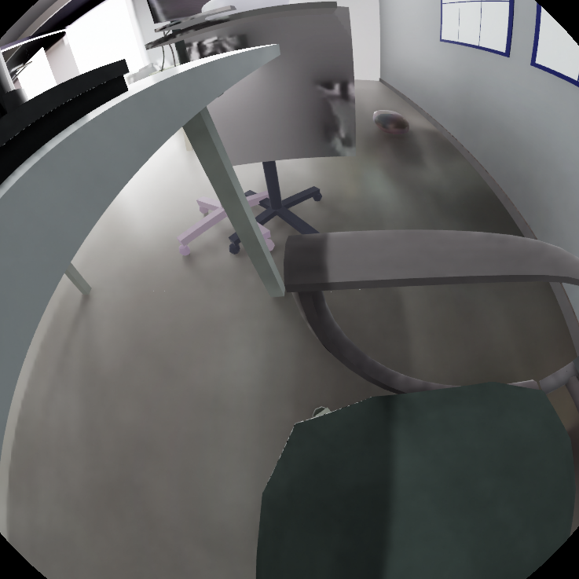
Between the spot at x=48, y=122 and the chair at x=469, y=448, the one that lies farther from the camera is the chair at x=469, y=448.
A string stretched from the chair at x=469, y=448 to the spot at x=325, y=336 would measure 0.25 metres.
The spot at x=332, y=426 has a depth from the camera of 0.30 metres.
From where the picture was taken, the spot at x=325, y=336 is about 0.27 metres away.
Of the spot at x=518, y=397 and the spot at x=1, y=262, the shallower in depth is the spot at x=1, y=262.
